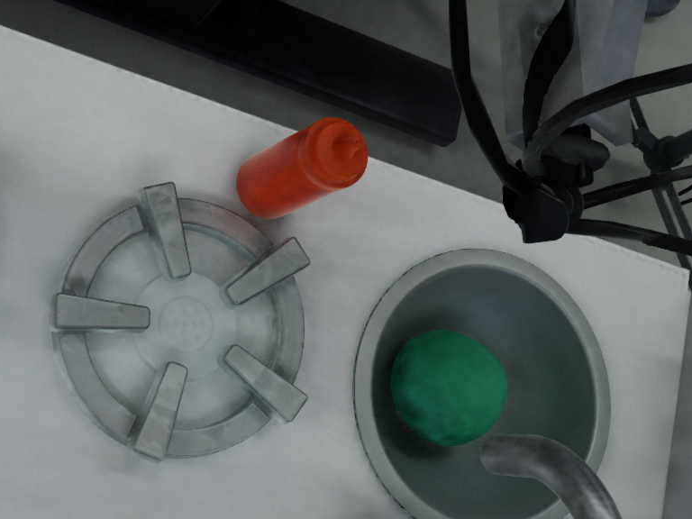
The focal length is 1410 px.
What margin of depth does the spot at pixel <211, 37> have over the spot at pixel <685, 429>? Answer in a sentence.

The gap is 38.4 cm.

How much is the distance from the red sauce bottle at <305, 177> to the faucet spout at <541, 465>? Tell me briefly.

17.5 cm

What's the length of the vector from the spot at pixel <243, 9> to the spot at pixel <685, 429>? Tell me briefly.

~58.9 cm

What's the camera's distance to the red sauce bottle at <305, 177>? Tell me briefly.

Depth: 67.7 cm.

